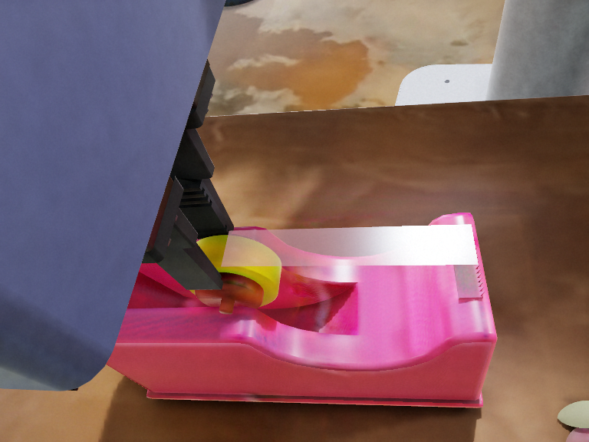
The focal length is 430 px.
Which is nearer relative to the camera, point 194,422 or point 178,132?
point 178,132

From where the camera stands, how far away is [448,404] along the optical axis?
230 millimetres

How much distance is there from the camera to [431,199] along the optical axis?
1.033 ft

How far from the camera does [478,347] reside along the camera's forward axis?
0.560ft

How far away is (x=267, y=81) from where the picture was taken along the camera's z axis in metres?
1.717

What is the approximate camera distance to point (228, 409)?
10.27 inches

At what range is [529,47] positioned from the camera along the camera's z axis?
62.8cm

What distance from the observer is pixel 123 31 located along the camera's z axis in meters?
0.095

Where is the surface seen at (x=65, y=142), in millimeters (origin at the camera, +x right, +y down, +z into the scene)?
(-41, -14, 77)

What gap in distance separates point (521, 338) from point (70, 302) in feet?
0.812

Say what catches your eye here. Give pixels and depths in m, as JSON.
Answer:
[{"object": "yellow tape roll", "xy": [251, 258], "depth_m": 0.178}]

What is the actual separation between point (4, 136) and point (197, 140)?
9.2 cm

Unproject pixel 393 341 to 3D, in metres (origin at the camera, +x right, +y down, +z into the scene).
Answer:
(0.046, 0.056, 0.204)

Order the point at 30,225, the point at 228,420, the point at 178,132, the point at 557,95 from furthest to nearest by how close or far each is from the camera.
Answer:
the point at 557,95 → the point at 228,420 → the point at 178,132 → the point at 30,225

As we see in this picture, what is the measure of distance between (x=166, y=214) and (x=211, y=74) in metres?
0.062

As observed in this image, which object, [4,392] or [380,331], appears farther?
[4,392]

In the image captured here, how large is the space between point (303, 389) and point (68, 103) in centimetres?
20.1

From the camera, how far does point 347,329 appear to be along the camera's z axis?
0.736ft
